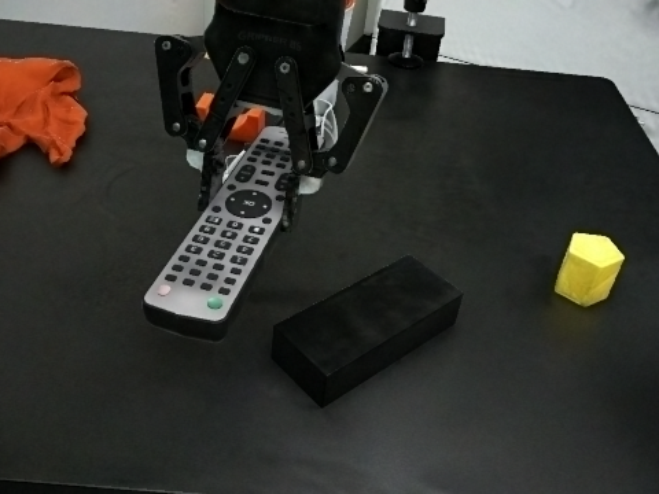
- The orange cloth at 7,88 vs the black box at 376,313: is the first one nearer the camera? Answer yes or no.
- No
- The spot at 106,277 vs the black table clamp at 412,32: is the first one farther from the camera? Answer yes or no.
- No
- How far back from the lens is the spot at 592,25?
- 1.842 m
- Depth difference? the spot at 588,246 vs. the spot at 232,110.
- 0.104 m
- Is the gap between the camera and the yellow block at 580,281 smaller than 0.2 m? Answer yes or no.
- No
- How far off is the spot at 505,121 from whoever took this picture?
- 0.772 m
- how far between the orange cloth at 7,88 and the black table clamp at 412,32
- 0.426 m
